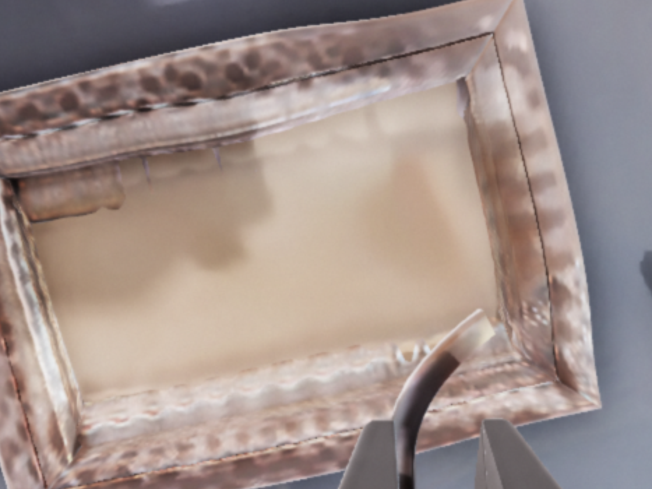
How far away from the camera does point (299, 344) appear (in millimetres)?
140

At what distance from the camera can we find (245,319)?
140 mm

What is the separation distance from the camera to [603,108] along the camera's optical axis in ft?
0.462

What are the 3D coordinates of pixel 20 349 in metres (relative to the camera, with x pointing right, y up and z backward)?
(-0.048, -0.017, -0.136)

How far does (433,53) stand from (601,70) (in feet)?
0.099

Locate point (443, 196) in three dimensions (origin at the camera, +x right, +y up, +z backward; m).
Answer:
(0.019, 0.008, -0.137)

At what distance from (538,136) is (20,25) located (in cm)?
8.6

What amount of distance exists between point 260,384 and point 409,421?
0.153ft

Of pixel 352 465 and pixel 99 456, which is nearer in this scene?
pixel 352 465

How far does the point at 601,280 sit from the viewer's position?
0.143m

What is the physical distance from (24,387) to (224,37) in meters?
0.065

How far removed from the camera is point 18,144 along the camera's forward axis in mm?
135

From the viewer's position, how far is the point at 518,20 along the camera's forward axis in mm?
131

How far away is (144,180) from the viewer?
5.48 inches

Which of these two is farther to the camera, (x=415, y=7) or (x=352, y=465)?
(x=415, y=7)

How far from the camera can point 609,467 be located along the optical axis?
5.70 inches
